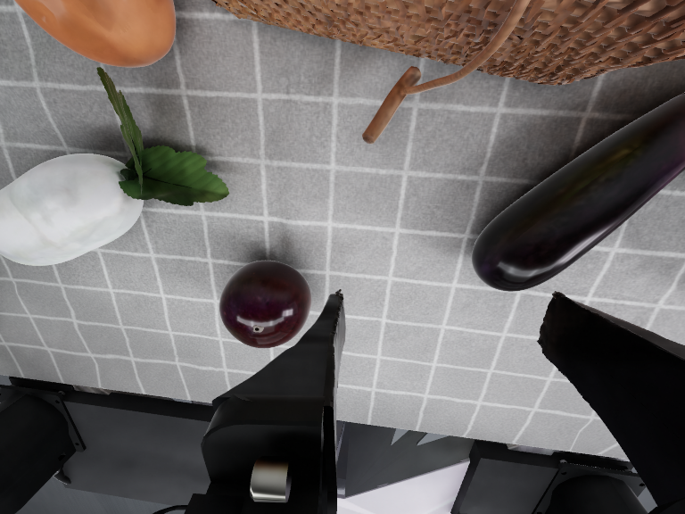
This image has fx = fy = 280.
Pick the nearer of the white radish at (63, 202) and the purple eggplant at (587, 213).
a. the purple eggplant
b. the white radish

a

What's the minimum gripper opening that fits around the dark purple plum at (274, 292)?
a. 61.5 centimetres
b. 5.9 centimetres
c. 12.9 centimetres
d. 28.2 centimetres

b

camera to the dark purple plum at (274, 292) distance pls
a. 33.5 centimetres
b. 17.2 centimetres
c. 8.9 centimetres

b

